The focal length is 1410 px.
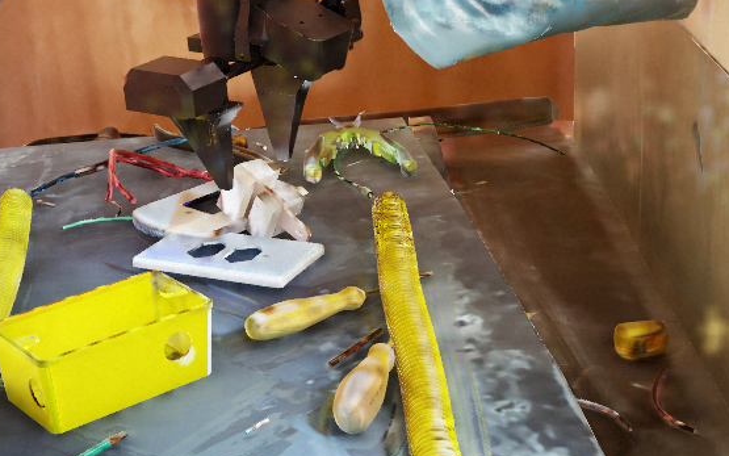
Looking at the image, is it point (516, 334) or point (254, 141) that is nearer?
point (516, 334)

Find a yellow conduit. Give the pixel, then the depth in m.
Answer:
(403, 291), 0.842 m

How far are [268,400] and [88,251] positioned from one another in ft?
0.909

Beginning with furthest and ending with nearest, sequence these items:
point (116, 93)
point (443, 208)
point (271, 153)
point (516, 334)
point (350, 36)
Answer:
point (116, 93), point (271, 153), point (443, 208), point (350, 36), point (516, 334)

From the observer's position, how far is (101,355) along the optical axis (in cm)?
76.4

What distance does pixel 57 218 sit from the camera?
42.39 inches

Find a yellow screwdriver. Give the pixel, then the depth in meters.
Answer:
(272, 322), 0.844 meters

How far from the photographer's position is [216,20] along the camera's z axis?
0.951 metres

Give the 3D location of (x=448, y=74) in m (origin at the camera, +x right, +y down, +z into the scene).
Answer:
(0.094, -0.172, 1.576)

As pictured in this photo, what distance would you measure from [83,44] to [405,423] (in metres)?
1.107

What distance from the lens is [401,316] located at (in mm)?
815

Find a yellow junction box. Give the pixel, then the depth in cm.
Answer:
[49, 373], 74.5 cm

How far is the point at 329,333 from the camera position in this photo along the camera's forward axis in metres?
0.863

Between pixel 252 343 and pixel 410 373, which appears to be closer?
pixel 410 373

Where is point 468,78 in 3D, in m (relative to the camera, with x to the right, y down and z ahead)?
(0.116, -0.167, 1.569)

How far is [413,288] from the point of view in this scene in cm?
84.7

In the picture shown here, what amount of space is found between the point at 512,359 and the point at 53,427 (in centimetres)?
26.2

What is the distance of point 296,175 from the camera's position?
1.143 meters

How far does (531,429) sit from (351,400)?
0.319 ft

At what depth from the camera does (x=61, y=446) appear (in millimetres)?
751
